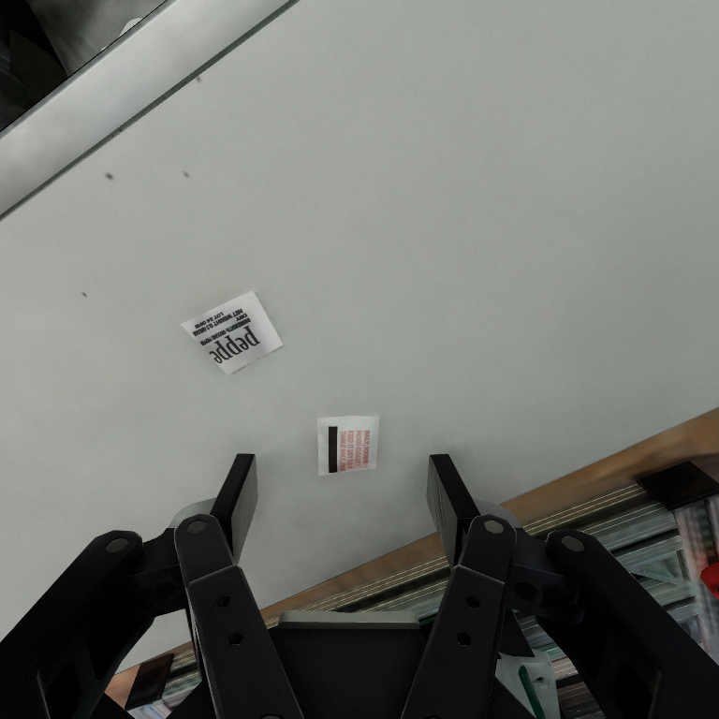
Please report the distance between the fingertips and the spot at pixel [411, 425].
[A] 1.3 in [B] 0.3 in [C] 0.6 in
[A]
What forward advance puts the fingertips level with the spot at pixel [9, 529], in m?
0.010 m
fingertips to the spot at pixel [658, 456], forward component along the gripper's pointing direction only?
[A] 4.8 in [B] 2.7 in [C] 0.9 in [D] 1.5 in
[A]
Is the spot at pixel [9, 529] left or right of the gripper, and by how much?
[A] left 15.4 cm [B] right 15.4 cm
[A]
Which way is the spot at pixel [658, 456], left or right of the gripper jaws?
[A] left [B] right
[B]
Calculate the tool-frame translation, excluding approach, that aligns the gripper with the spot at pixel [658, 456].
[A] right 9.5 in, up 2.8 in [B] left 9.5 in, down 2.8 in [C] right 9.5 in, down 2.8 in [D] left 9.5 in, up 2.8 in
[C]
